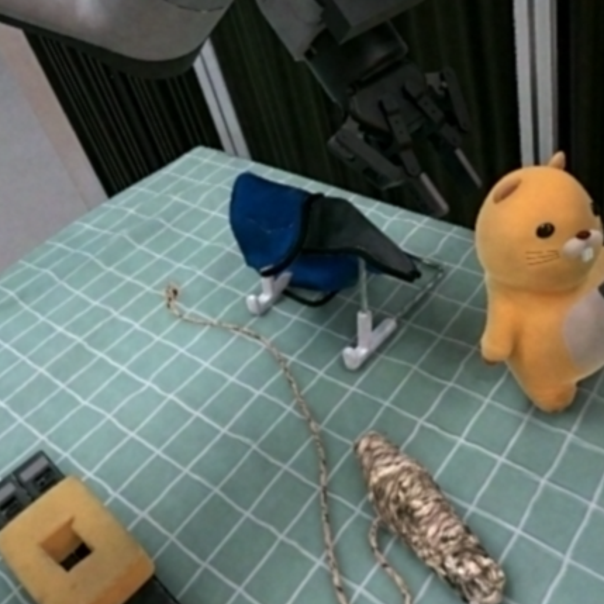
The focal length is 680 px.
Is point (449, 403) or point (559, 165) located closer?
point (559, 165)

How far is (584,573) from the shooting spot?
1.515 ft

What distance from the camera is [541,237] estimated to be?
1.511 ft

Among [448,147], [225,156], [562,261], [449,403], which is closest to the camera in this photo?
[562,261]

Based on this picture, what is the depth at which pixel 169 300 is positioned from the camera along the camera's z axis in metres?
0.783

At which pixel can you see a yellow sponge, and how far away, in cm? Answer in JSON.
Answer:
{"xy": [26, 535], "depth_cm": 55.4}

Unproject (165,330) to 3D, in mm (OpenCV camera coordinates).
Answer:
(-142, 27, 756)

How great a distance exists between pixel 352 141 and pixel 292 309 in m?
0.257

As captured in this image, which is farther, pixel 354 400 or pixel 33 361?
pixel 33 361

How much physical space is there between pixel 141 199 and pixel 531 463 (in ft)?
2.117

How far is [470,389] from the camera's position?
1.954ft

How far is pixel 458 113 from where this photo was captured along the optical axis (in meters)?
0.551

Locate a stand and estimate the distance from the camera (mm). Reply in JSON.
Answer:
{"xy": [366, 338], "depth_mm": 643}

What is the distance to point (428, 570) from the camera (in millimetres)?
496

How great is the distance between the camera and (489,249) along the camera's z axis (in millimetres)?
496

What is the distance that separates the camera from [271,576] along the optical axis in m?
0.528

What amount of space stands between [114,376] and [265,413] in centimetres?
17.7

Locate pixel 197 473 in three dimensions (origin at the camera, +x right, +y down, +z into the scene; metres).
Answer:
(-0.085, 0.143, 0.611)

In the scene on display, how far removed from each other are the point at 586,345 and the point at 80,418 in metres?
0.470
